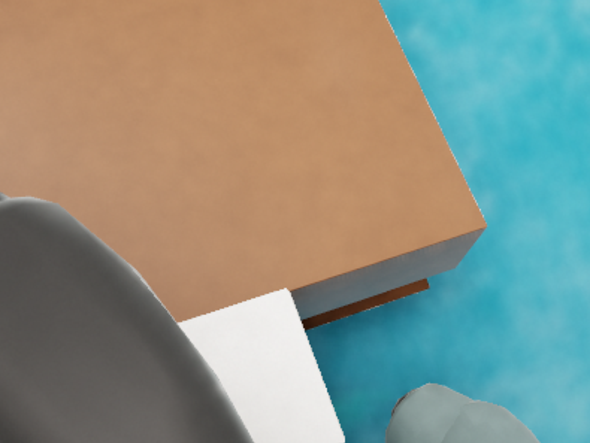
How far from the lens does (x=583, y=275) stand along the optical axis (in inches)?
7.16

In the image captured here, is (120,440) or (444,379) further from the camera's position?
(444,379)

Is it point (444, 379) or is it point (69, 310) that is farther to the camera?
point (444, 379)

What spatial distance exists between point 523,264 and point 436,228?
58mm

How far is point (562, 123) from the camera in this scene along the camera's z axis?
0.19 meters

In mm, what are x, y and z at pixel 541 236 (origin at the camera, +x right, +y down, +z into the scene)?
(57, 3, 182)

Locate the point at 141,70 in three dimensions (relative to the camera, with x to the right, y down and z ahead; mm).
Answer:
(-26, -26, 138)

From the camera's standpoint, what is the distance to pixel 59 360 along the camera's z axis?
0.05 meters

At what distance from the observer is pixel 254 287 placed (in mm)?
124

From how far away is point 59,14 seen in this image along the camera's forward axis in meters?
0.14

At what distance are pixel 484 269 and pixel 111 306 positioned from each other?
0.460ft

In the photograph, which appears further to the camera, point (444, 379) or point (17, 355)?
point (444, 379)

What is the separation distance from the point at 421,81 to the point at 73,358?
0.491 feet

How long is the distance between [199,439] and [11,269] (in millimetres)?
18

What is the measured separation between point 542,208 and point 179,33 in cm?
9.3

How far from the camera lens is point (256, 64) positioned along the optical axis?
0.14 metres

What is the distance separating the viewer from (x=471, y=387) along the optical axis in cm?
17.3

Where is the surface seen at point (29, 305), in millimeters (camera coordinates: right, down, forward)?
(-16, 5, 50)

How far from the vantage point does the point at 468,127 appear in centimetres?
18.4

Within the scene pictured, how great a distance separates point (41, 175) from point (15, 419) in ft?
0.29

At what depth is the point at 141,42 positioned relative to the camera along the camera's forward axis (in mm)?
140
